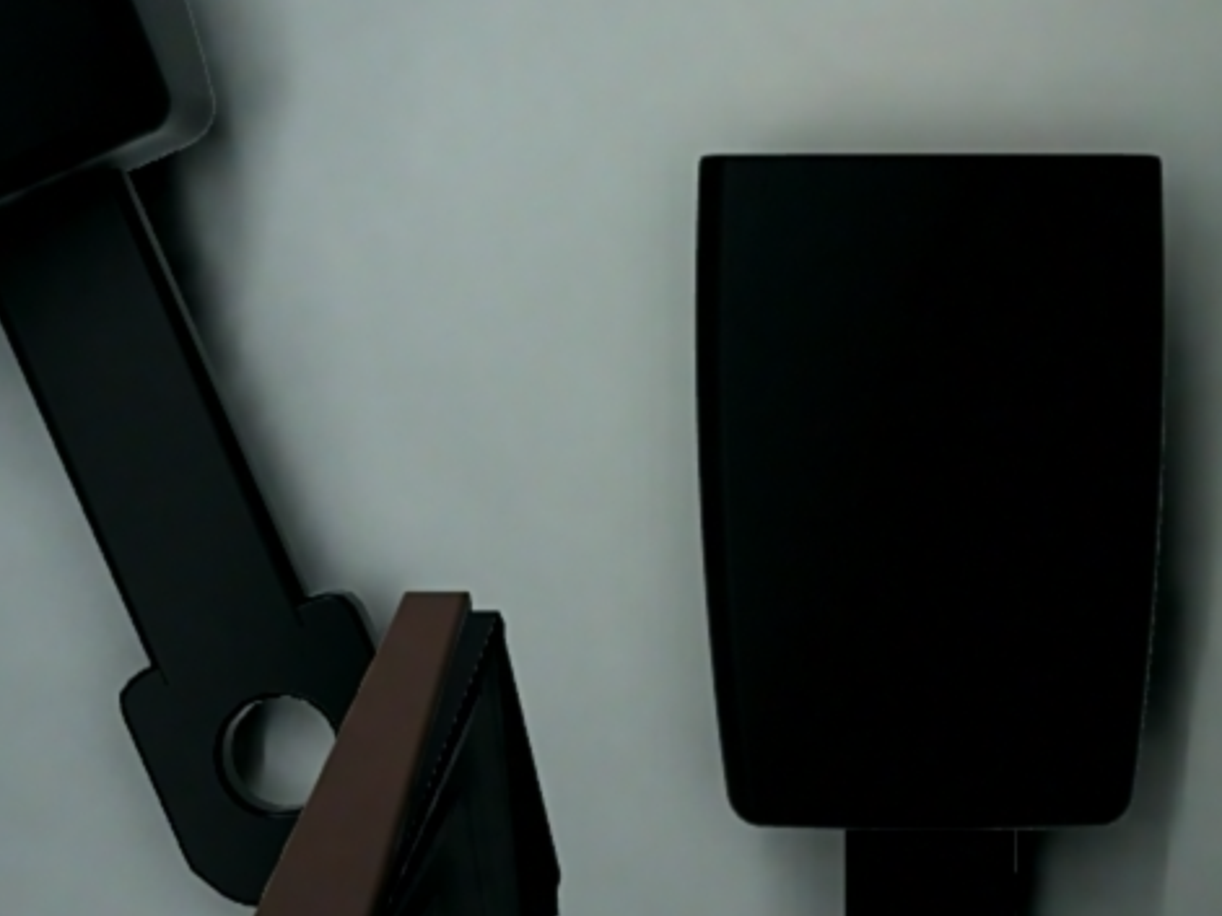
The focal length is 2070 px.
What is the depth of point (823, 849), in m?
0.244
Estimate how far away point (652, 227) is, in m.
0.247
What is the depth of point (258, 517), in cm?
23.7
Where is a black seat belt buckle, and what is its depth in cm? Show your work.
Pixel: (906, 460)
Edge pixels: (705, 591), (1154, 591)
Span in the image = 1154 - 705 = 449 px
Physical span: about 4.7 cm
Distance from the camera = focal length * physical span / span in the image = 2070 * 4.7 / 449 = 21.7 cm
